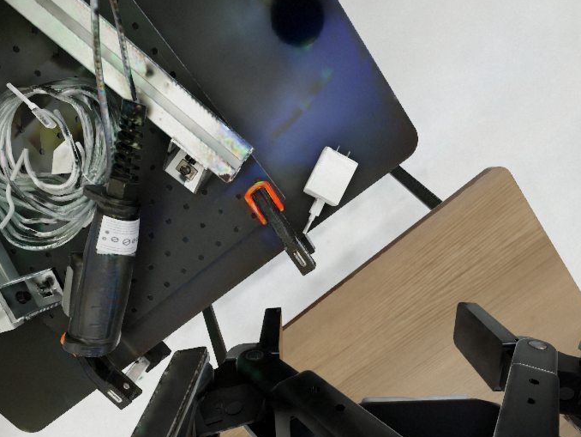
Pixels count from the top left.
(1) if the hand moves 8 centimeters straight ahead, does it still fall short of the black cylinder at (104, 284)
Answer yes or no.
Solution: yes
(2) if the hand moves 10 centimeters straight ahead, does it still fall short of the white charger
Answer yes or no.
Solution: yes
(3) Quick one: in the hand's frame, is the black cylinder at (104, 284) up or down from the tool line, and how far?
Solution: down 4.7 centimeters
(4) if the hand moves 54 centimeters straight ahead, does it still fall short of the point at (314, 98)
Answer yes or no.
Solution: no
